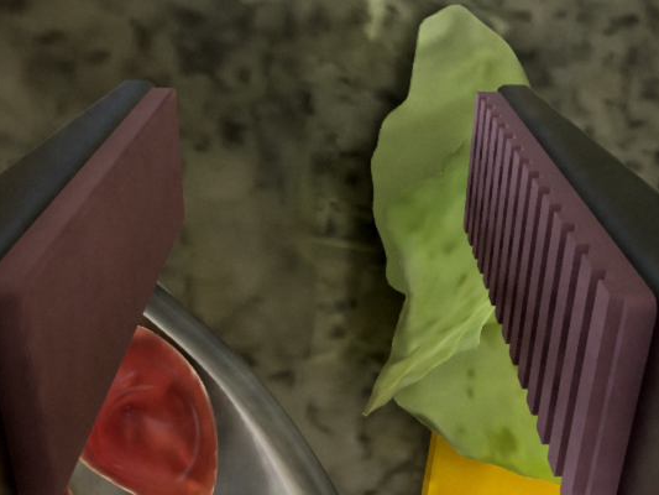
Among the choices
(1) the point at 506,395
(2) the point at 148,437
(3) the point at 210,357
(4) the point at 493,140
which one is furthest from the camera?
(1) the point at 506,395

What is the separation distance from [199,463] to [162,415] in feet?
0.06

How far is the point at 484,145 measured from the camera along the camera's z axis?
0.316 ft

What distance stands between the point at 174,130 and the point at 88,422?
1.84 inches

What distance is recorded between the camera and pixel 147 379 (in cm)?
21.1

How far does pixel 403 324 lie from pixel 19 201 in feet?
0.49

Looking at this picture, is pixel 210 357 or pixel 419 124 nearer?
pixel 210 357

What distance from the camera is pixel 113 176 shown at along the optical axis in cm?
7.4

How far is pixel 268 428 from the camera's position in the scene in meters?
0.13

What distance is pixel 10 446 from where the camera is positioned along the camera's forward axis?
58mm

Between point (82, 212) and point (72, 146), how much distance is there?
1.5 cm

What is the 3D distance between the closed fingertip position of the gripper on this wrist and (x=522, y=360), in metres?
0.04

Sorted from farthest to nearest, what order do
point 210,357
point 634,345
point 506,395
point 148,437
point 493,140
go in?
point 506,395
point 148,437
point 210,357
point 493,140
point 634,345

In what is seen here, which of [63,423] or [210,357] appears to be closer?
[63,423]

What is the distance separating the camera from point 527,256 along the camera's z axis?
7.4cm

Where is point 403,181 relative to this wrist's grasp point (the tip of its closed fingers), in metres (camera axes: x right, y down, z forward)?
(0.024, -0.008, 0.134)

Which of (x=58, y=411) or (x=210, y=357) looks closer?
(x=58, y=411)

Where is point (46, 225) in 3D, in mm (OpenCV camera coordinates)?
(-23, -2, 61)

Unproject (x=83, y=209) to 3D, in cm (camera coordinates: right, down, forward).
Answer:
(-2.1, -0.3, 6.5)

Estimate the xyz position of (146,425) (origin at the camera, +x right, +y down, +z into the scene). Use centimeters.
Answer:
(-5.2, 5.0, 22.0)

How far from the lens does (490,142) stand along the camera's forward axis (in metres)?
0.09

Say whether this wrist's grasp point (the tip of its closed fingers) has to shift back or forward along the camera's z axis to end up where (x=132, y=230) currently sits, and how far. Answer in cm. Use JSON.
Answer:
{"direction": "back", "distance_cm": 2.6}

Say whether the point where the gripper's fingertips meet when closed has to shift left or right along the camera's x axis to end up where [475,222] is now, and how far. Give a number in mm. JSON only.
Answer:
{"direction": "right", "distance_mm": 20}

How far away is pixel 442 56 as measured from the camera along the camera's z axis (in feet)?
0.77

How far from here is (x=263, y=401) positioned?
0.415ft

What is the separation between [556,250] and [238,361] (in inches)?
2.79

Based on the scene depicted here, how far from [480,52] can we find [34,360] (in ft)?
0.69
